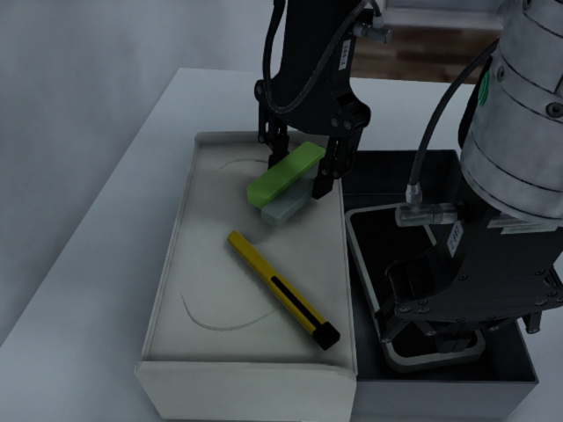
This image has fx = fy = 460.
Operator: Is the point at x=324, y=116 more in the foreground than the point at x=385, y=114? True or false?
Robot: true
Operator: What's the range from the camera to the green block at pixel x=287, y=175? Answer in a sentence.
Robot: The green block at pixel x=287, y=175 sits 36.7 cm from the camera.
Operator: Please give distance of the green block at pixel x=287, y=175 from the point at x=179, y=229. Answer in a sentence.
Robot: Measured in 3D, the distance from the green block at pixel x=287, y=175 to the point at x=179, y=229 is 9.6 cm.
Operator: Determine whether the point at x=179, y=229 is positioned farther from the camera than the point at x=223, y=105. True or false?
Robot: false
Operator: Estimate the true distance between the point at x=481, y=184 and the point at x=324, y=116. Answer in a sentence.
Robot: The distance of the point at x=481, y=184 from the point at x=324, y=116 is about 17.2 cm.
